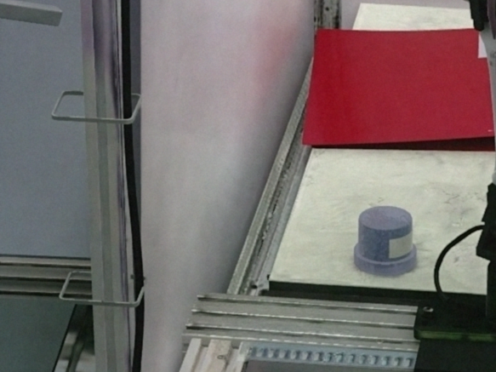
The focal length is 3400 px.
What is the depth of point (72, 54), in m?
3.91
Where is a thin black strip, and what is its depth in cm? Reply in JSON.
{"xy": [124, 8], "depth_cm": 292.7}
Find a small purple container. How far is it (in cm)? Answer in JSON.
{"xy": [385, 233], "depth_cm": 342.2}
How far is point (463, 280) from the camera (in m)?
3.43
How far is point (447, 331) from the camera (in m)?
3.29
